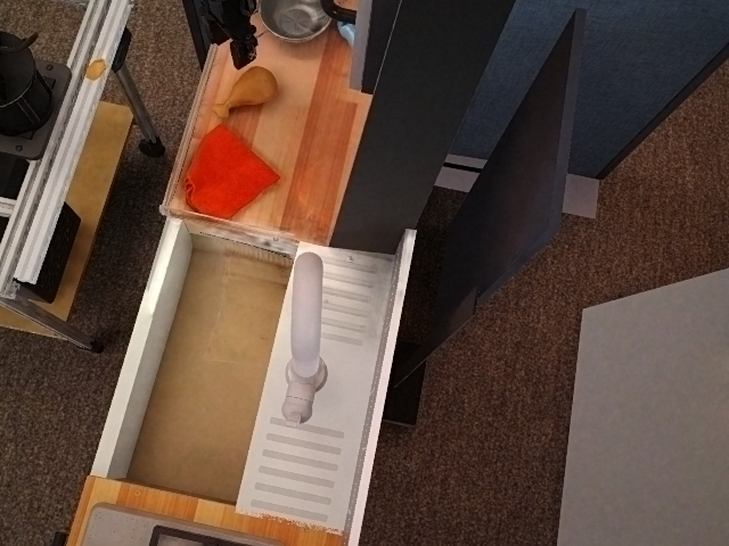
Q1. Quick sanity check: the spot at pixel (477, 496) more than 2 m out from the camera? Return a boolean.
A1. False

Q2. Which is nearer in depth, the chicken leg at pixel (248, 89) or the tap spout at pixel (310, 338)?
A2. The tap spout

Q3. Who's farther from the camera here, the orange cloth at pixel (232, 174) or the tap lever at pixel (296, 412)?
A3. The orange cloth

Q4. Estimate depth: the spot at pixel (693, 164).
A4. 1.50 m

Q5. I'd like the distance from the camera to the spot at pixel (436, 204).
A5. 1.43 m

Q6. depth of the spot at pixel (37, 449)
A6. 1.24 m

